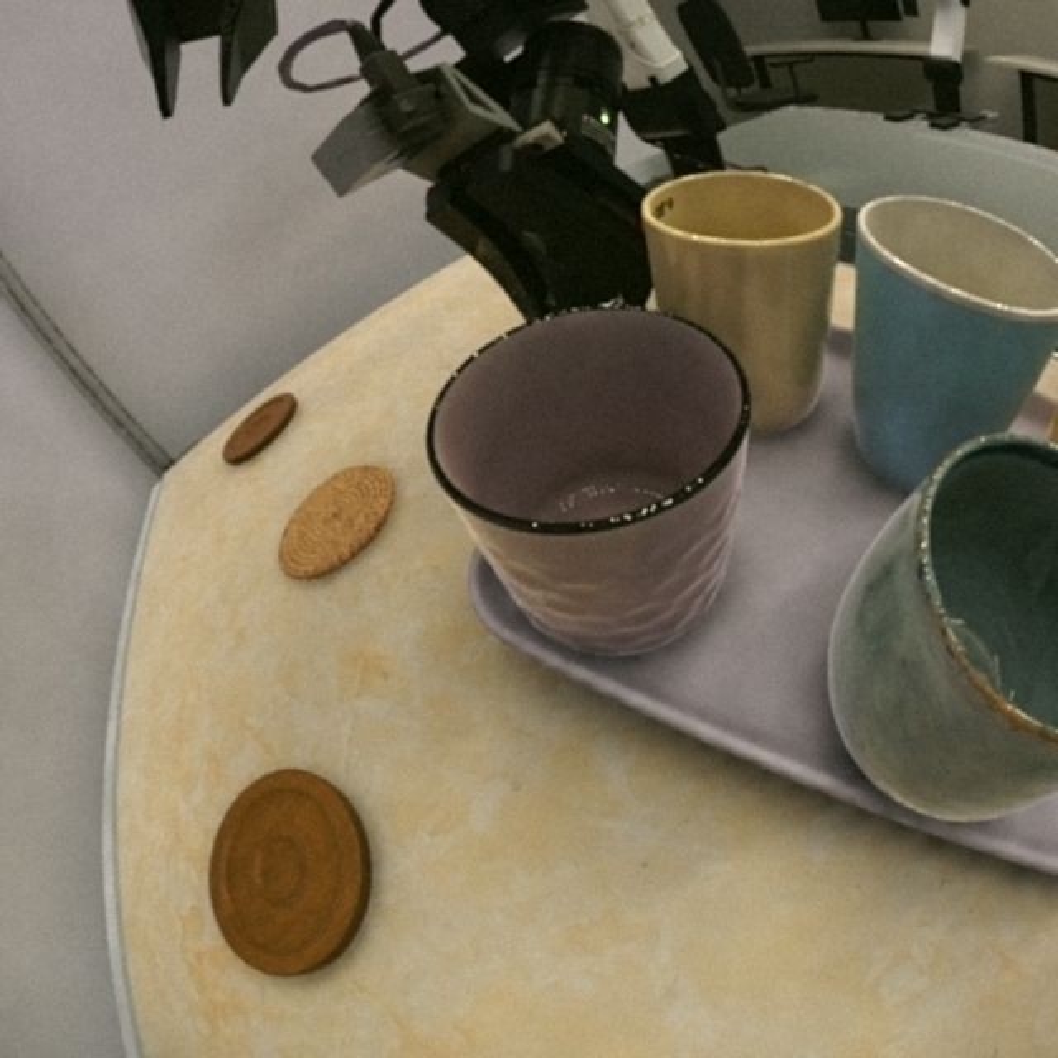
**Question:** What's the purple cup at [630, 486]'s width in cm?
**Answer:** 8.3

**Question:** Compute the depth of the purple cup at [630, 486] in camera coordinates. Give it in cm.
**Answer:** 22.1

**Question:** Which would the camera see as farther away: the brown coaster at [300, 838] or the light brown coaster at [339, 526]?
**Answer:** light brown coaster

